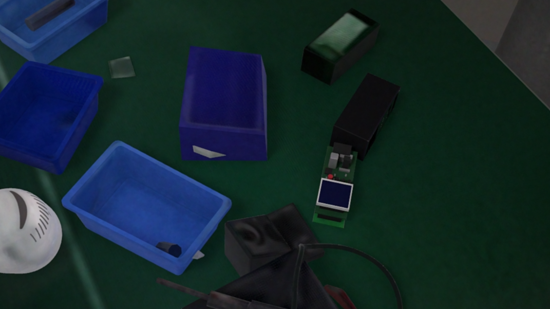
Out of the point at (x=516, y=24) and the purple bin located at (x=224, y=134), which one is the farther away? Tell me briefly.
My answer is the point at (x=516, y=24).
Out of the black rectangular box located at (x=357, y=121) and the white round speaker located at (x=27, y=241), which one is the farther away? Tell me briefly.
My answer is the black rectangular box.
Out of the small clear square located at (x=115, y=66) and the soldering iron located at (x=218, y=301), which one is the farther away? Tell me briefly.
My answer is the small clear square.
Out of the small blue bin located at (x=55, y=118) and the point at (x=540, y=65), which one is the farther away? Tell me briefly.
My answer is the point at (x=540, y=65).
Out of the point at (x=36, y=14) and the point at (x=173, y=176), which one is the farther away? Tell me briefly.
My answer is the point at (x=36, y=14).
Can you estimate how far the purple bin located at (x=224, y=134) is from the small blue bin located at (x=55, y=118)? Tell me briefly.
21.2cm or so.
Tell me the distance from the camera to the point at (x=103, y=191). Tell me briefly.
72.2cm, roughly.
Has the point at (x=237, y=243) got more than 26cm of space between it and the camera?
yes
